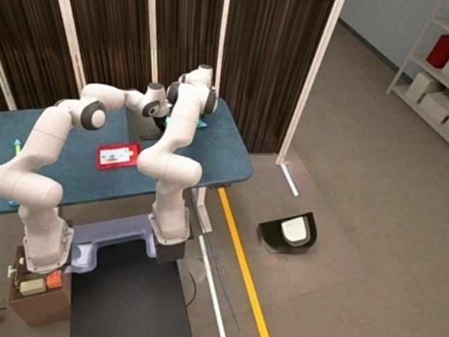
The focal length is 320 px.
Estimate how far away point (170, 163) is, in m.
1.209
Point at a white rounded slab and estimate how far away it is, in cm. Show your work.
Pixel: (293, 234)
Edge pixels: (293, 219), (299, 246)
Size in the image = sqrt((299 - 293)^2 + (246 - 219)^2) = 28 px
Actual size ≈ 18.1 cm
Distance = focal length * actual size / size in the image = 320 * 18.1 / 28 = 206.9 cm
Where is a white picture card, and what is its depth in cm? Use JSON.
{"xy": [122, 153], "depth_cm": 170.7}
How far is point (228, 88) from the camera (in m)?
2.226
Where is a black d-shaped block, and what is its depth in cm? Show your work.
Pixel: (272, 238)
Edge pixels: (259, 243), (316, 230)
Size in the image = sqrt((316 - 259)^2 + (243 - 230)^2) = 58 px
Actual size ≈ 41.5 cm
Distance = focal length * actual size / size in the image = 320 * 41.5 / 58 = 229.0 cm
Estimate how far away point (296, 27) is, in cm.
194.9
